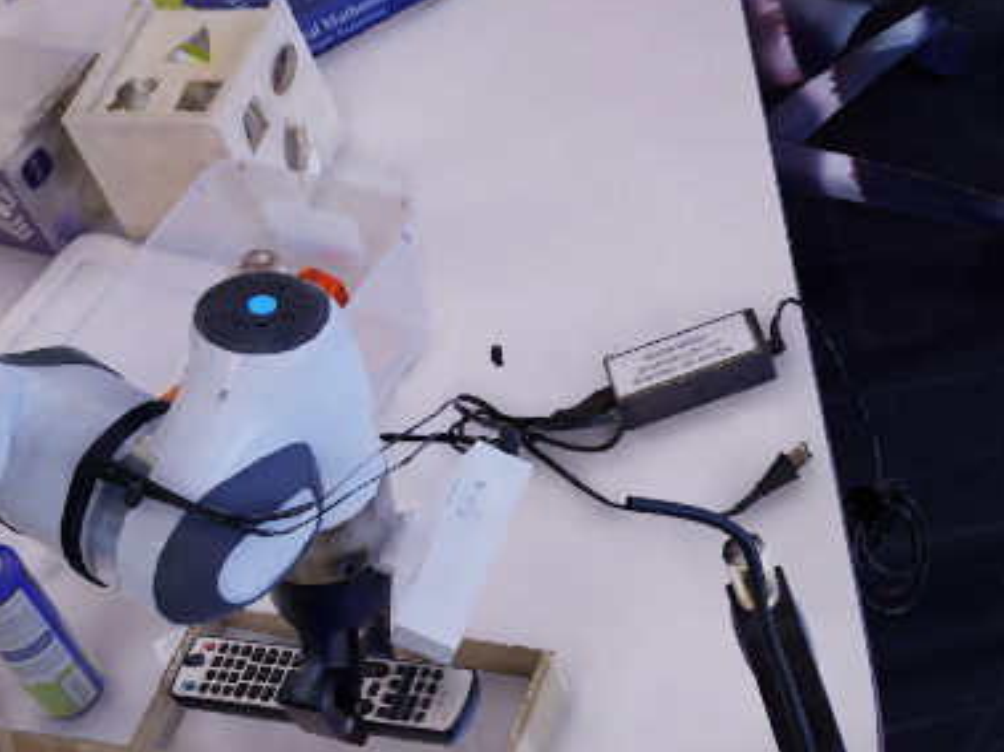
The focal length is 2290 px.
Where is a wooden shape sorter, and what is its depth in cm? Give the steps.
Position in the image: (147, 166)
Edges: (74, 145), (313, 57)
Span in the image = sqrt((313 - 74)^2 + (145 - 57)^2) = 255 px
Actual span: about 19.9 cm
Distance = focal length * actual span / span in the image = 2290 * 19.9 / 255 = 178.7 cm
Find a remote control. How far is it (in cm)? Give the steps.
Position in the image: (391, 713)
Edges: (414, 741), (426, 662)
Span in the image = sqrt((426 - 414)^2 + (741 - 662)^2) = 80 px
Actual span: about 5.1 cm
Distance = focal length * actual span / span in the image = 2290 * 5.1 / 80 = 146.0 cm
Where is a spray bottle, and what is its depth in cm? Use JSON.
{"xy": [49, 652], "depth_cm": 150.4}
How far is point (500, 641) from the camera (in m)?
1.484
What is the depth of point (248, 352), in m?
1.118
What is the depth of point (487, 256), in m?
1.720
